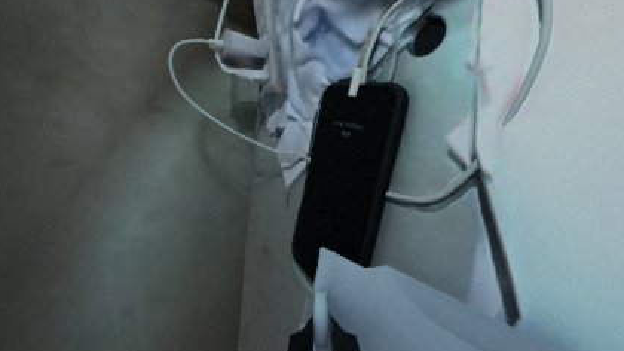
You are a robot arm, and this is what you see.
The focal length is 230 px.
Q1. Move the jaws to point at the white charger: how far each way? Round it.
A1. Left by 8 cm, up by 22 cm.

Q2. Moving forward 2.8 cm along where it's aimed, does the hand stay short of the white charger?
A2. Yes.

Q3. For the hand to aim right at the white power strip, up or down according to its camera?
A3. Up.

